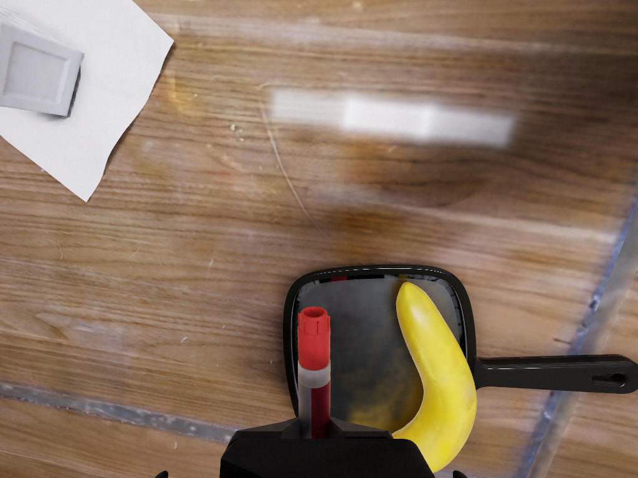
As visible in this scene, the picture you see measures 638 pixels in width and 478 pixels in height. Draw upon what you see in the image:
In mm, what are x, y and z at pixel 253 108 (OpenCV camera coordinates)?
(-46, -92, 204)

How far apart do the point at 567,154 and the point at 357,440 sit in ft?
0.69

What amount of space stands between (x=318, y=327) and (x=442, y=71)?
17.4 centimetres

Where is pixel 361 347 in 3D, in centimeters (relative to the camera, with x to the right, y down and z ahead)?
(3.5, 8.9, 23.8)

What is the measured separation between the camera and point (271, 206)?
8.70 inches

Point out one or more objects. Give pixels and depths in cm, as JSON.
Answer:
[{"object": "yellow banana", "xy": [453, 406], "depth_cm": 19.9}]

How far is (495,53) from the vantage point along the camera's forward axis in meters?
0.18

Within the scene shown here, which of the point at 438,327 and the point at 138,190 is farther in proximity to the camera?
the point at 138,190

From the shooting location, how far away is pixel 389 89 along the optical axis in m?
0.19

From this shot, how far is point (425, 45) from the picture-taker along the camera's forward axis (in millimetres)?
181

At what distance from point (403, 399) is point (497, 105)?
234 millimetres

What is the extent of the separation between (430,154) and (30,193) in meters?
0.32

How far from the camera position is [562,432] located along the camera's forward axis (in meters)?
0.24

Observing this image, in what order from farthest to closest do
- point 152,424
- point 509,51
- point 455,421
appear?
point 152,424, point 455,421, point 509,51

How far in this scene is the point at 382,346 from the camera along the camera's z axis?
235mm

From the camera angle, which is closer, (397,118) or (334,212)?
(397,118)

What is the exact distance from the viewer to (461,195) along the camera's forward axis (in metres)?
0.20

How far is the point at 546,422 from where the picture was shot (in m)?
0.24
